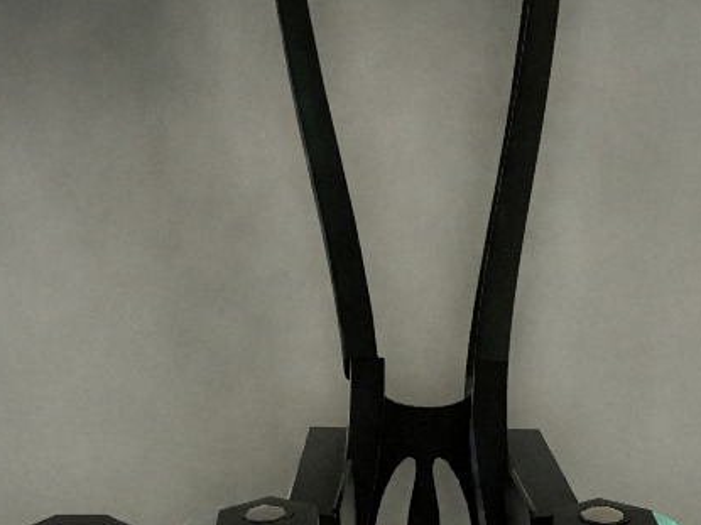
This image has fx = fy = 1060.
- How far does the spot at pixel (x=112, y=370) lie from the point of view of this shot, in centimeters?
- 19.0 cm from the camera.
- From the spot at pixel (x=112, y=370), how far is the spot at pixel (x=384, y=90), in centimeters?
- They're about 7.3 cm apart.
- Is the spot at pixel (x=244, y=259) more distant from the camera than 30 cm? Answer yes or no.
- no
- How distant is the spot at pixel (x=244, y=259) from the spot at pixel (x=576, y=54), in centimeters?
- I'd say 7.5 cm.
- At what distance from the camera does the spot at pixel (x=384, y=90) appear, in centimeters?
- I'd estimate 20.4 cm.
- Guess how far the spot at pixel (x=85, y=100) is from the lens. In centimeters, please.
- That's 20.5 cm.
- In this photo, does the spot at pixel (x=576, y=54) lie less than 10 cm from the point the shot was taken from? Answer yes or no.
- no
